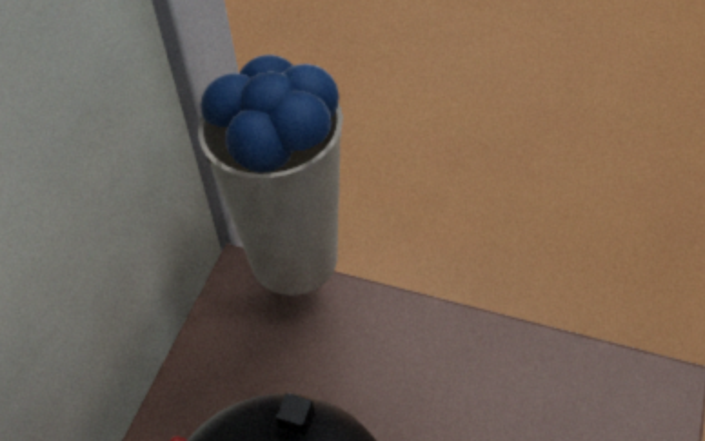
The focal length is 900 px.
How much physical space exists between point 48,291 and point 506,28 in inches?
49.07

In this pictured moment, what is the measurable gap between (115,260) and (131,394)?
100 millimetres

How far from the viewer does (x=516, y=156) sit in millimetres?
1357

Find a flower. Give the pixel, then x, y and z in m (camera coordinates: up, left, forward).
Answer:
(280,117), at (0.045, 0.031, 0.391)

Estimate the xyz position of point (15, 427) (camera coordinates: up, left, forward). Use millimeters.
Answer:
(-97, 158, 413)

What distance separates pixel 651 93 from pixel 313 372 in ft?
3.526

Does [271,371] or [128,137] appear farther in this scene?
[271,371]

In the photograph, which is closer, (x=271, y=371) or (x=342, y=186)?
(x=271, y=371)

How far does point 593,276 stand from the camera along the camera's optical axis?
4.000 ft

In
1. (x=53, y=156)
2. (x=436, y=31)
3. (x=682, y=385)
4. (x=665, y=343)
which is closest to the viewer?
(x=53, y=156)

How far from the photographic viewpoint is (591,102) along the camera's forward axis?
141.7 centimetres

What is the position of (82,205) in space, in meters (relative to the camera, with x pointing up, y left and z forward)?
(0.007, 0.130, 0.425)

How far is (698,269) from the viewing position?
1.218 metres

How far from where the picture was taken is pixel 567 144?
4.484 feet

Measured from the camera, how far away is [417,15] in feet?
5.166

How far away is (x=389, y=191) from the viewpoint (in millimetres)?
1329

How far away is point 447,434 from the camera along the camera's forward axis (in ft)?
1.553

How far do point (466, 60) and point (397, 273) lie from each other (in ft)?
1.439
